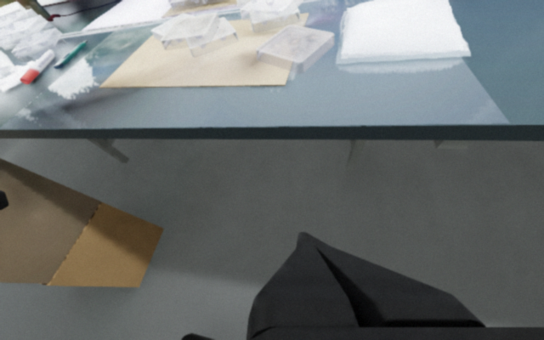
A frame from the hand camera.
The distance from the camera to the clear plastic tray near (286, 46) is 0.321 m.
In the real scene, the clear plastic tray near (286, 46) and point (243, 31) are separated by 0.164 m, point to point.
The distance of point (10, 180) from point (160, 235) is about 0.594 m.
